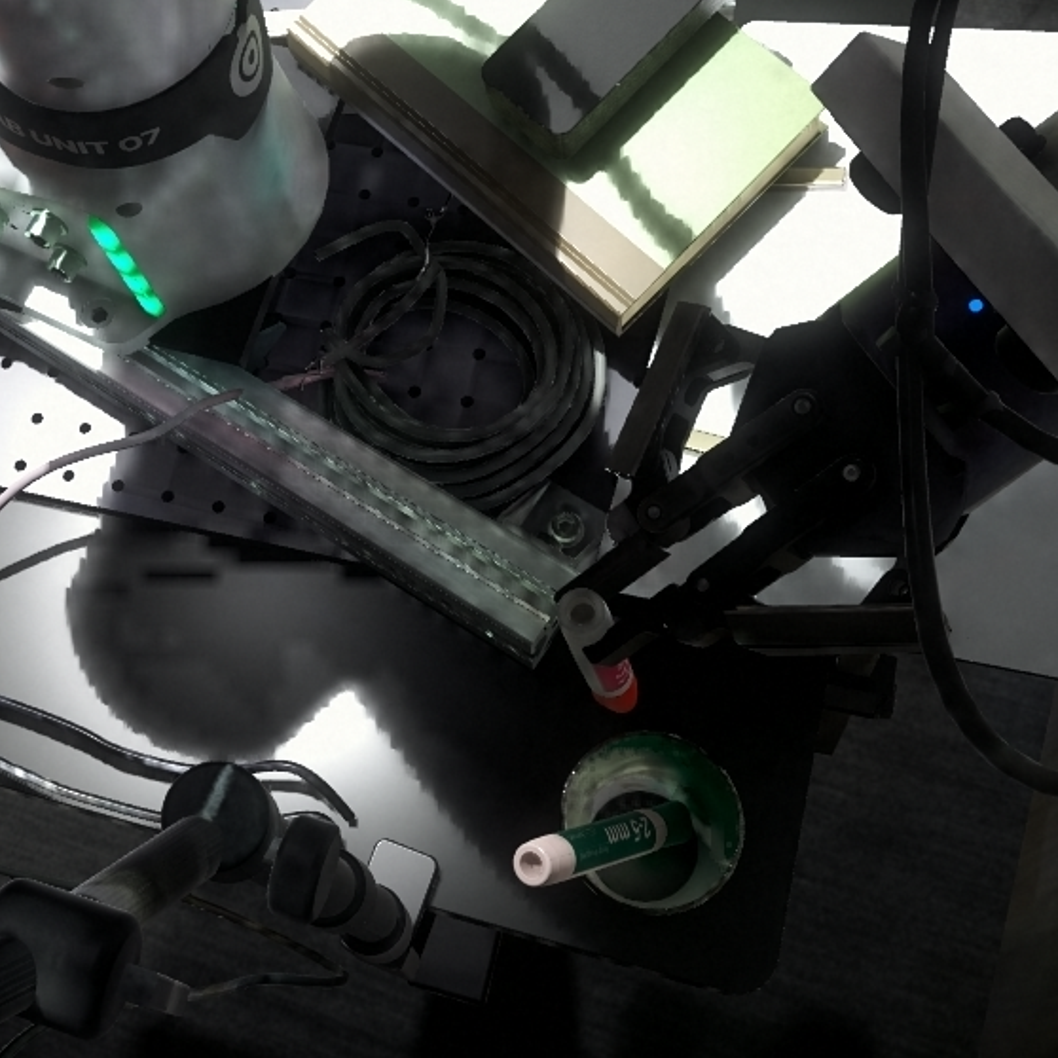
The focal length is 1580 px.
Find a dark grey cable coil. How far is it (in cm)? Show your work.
Pixel: (423, 262)
Endpoints: (320, 248), (566, 458)
Apparent span = √((566 - 320)² + (458 - 248)²) = 323 px
True span ≈ 15.8 cm
Depth = focal length × true span / apparent span = 1580 × 15.8 / 323 = 77.3 cm
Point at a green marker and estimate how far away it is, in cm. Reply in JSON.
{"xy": [533, 871], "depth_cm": 57.2}
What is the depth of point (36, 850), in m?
1.616
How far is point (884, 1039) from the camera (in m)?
1.423
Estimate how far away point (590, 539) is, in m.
0.707
